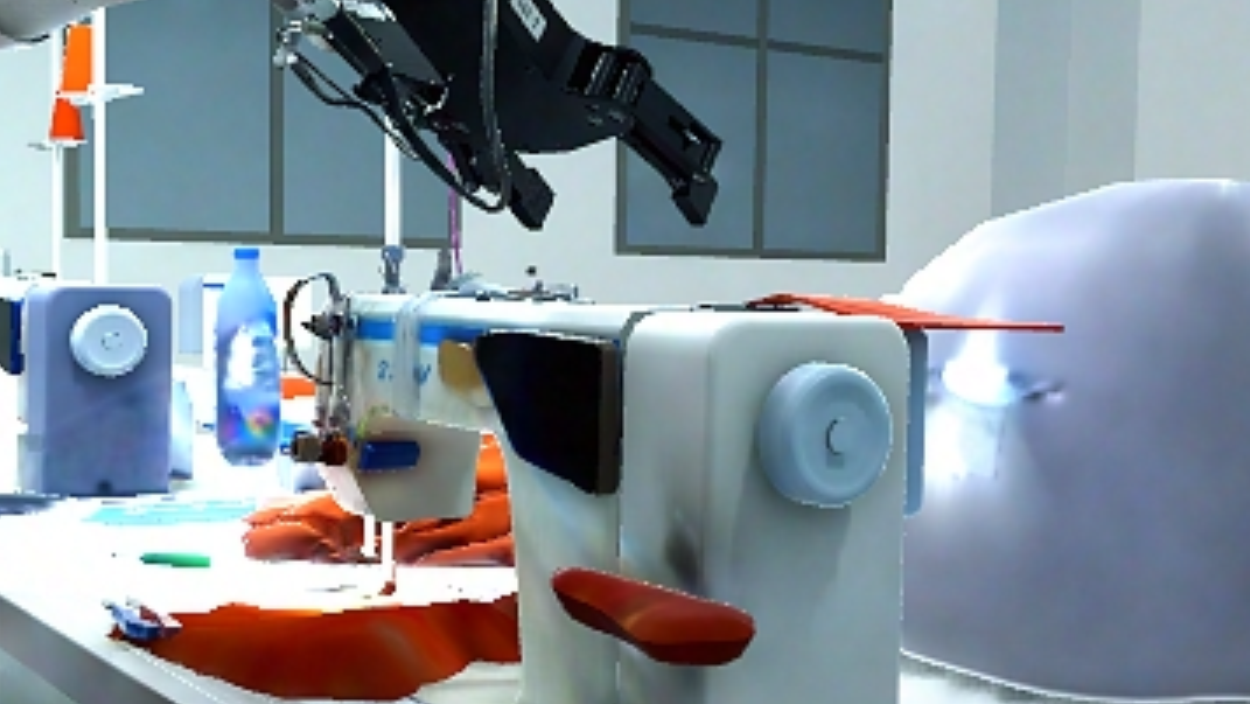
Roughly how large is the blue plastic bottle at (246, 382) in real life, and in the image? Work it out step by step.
Real size: about 24.9 cm
Edge pixels: (246, 260), (246, 469)
Size in pixels = 469 - 260 = 209 px
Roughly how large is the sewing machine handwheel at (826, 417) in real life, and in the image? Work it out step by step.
Real size: about 6.7 cm
Edge pixels: (826, 365), (826, 506)
Size in pixels = 506 - 365 = 141 px
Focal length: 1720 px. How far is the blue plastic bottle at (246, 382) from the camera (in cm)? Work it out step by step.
Distance from the camera = focal length * real size / size in pixels = 1720 * 24.9 / 209 = 204.9 cm
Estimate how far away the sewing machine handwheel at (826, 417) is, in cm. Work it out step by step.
Distance from the camera = focal length * real size / size in pixels = 1720 * 6.7 / 141 = 81.7 cm
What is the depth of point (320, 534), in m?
1.417
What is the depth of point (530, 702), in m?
0.931
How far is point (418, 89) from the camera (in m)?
1.088
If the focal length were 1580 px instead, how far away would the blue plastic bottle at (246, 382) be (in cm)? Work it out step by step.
Distance from the camera = focal length * real size / size in pixels = 1580 * 24.9 / 209 = 188.2 cm
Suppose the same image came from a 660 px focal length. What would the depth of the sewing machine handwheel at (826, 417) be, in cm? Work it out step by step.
Distance from the camera = focal length * real size / size in pixels = 660 * 6.7 / 141 = 31.4 cm
